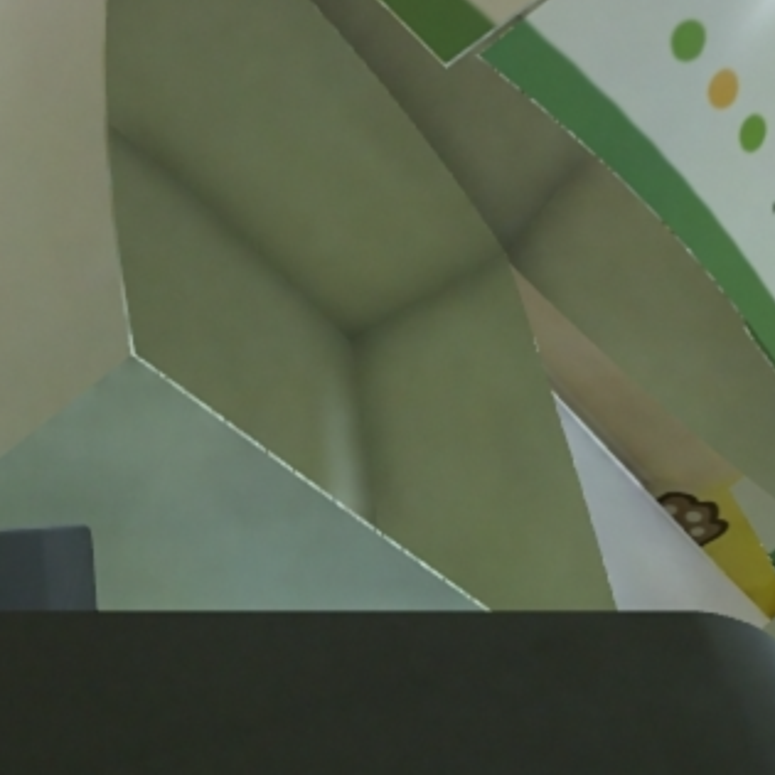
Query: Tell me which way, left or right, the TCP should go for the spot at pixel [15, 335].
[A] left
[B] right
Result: A
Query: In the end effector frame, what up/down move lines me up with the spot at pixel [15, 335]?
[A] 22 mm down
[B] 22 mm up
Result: B
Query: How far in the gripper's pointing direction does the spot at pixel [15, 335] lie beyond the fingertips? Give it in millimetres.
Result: 12 mm
